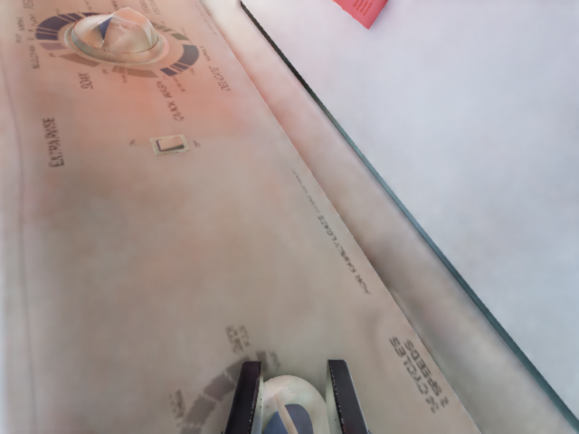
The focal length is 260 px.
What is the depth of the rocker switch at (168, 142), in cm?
16.5
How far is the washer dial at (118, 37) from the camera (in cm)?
18.8
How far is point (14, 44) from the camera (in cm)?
18.4
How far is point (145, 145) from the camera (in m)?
0.164
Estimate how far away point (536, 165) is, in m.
0.119
